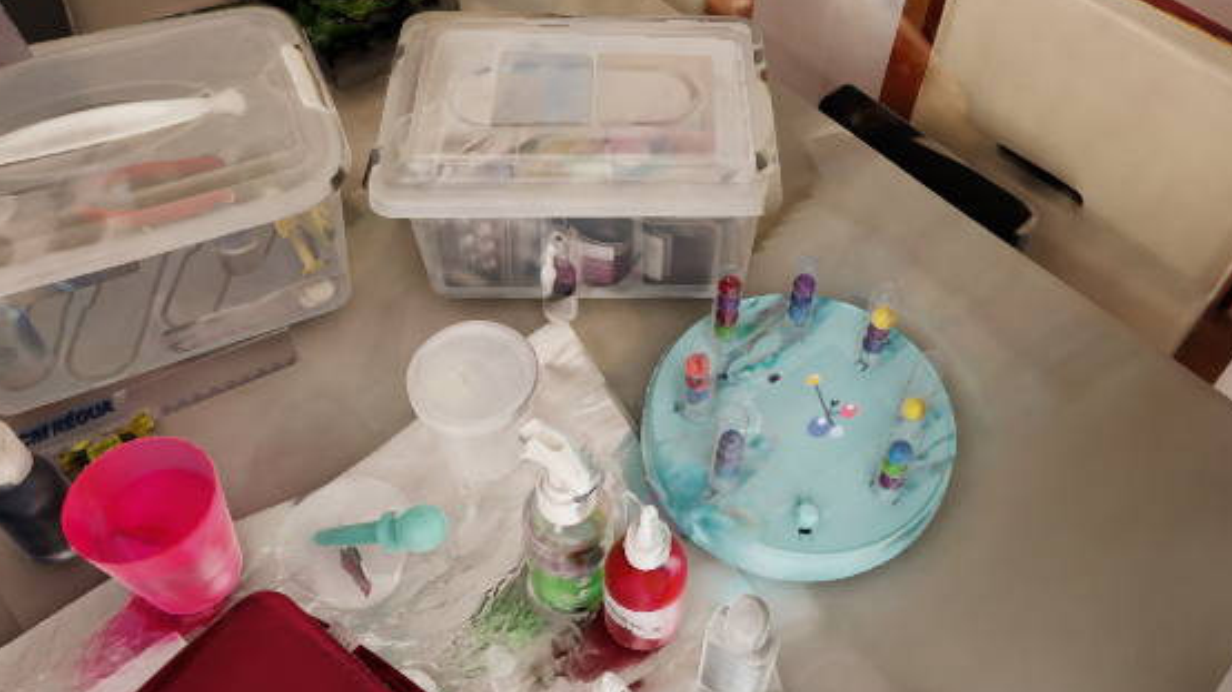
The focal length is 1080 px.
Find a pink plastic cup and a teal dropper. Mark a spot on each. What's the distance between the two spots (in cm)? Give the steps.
Pink plastic cup: pixel (181, 530), depth: about 51.9 cm
Teal dropper: pixel (425, 519), depth: about 53.3 cm
Gap in the image plane: about 11.4 cm
Depth gap = 53.3 - 51.9 = 1.4 cm
Total distance = sqrt(gap in the image plane^2 + depth gap^2) = sqrt(11.4^2 + 1.4^2) = 11.5 cm
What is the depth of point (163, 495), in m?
0.530
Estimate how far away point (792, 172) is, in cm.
79.8
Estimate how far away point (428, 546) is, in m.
0.534
